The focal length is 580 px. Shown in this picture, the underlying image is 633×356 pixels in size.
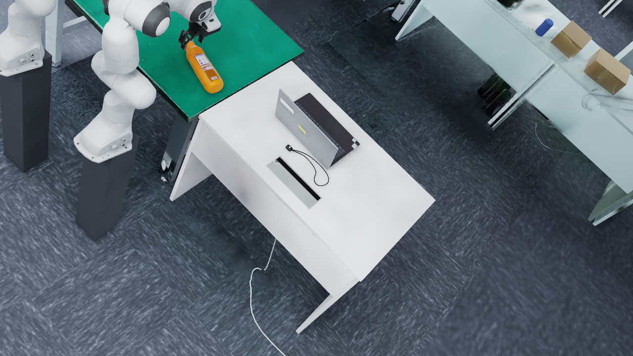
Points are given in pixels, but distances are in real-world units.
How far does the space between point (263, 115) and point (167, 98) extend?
43.6cm

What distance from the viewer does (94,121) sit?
217.7 cm

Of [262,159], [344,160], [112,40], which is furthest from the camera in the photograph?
[344,160]

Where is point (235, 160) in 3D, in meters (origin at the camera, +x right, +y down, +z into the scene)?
(-0.354, -0.077, 2.550)

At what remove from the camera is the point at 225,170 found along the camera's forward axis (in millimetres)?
2642

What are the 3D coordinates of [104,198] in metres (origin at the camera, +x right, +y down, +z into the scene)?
(-0.914, 0.089, 2.512)

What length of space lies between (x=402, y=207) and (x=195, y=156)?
102.7 centimetres

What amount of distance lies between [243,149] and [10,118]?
1065mm

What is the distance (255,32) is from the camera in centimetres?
294.3

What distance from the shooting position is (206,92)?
261.9cm

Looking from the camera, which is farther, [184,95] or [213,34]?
[213,34]

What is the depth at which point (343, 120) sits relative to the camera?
9.392ft

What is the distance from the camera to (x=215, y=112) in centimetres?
258.0

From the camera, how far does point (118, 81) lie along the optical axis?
1978 millimetres

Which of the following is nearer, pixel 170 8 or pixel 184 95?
pixel 170 8

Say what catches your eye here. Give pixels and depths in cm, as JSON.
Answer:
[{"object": "orange bottle", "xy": [208, 79], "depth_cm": 257.1}, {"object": "laptop", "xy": [315, 117], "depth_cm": 277.1}]

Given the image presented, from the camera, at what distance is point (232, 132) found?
8.393ft

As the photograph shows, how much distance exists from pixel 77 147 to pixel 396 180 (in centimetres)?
142.0
